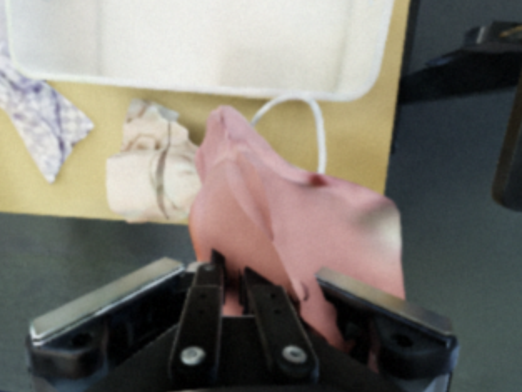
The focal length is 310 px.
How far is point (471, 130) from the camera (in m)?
1.093
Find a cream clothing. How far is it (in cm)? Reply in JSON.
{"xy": [140, 184], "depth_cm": 41.6}
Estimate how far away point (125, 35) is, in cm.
46.3
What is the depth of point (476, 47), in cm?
35.3
